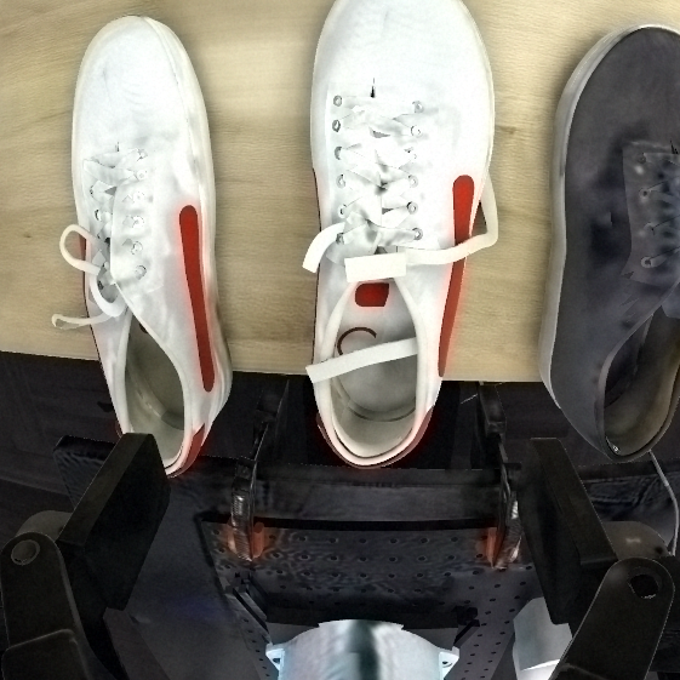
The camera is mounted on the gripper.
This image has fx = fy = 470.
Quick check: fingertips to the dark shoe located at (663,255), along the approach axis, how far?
The dark shoe located at (663,255) is 0.081 m ahead.
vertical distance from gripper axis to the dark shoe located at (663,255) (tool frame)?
Approximately 0.031 m up.
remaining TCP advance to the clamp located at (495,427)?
The clamp located at (495,427): 0.216 m.
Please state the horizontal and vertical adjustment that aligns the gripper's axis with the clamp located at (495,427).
In the gripper frame, pointing the fingers straight at the clamp located at (495,427) calls for a shift of 0.104 m right and 0.148 m down.
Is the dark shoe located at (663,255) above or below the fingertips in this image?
In the image, the dark shoe located at (663,255) is above the fingertips.
